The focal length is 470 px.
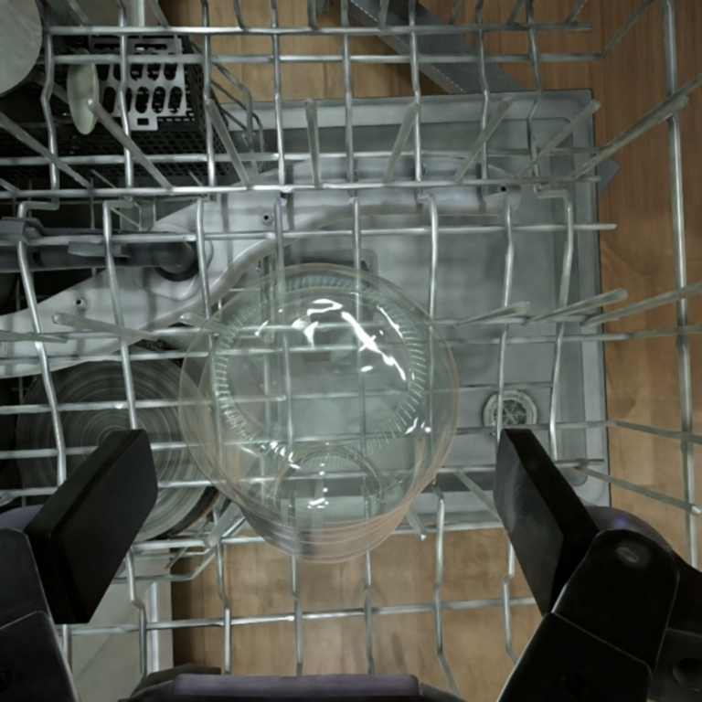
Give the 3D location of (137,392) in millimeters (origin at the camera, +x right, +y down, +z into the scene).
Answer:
(-201, 39, 443)

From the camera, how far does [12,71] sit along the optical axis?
0.251m

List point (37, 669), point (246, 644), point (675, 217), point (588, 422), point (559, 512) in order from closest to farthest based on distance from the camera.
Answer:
point (37, 669), point (559, 512), point (675, 217), point (588, 422), point (246, 644)

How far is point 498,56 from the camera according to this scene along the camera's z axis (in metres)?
0.283

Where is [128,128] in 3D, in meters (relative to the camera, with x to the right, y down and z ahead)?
(-0.127, -0.127, 0.269)

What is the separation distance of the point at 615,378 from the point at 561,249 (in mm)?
343

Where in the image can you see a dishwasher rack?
[249,131]

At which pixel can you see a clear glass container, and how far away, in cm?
[355,417], 11.3 cm

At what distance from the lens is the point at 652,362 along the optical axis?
0.869 m

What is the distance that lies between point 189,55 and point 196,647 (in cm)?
92.3

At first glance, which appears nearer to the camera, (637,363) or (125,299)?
(125,299)

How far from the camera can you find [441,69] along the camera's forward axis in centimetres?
78.1

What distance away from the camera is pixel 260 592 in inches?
33.35

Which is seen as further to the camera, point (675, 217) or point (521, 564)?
point (675, 217)

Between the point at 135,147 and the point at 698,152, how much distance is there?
1.037 metres

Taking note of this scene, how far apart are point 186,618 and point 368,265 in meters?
0.703

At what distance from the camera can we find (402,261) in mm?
671

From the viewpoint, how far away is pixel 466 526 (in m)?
0.261

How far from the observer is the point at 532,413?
2.192 feet
